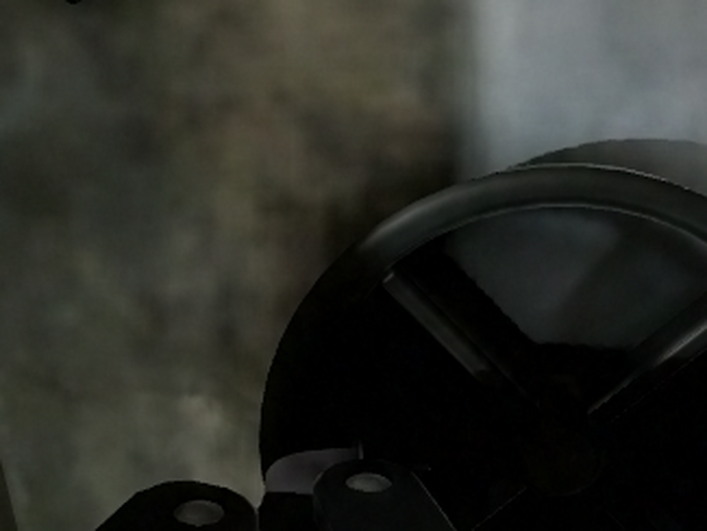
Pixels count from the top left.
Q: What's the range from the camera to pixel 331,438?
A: ~175 mm
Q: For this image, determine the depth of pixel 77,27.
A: ~166 mm
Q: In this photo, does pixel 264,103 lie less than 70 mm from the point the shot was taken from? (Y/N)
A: N
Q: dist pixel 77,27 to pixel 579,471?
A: ~92 mm
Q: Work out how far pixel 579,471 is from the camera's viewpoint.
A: ~162 mm
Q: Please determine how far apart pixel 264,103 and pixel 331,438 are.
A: ~49 mm
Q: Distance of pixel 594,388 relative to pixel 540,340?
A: ~10 mm
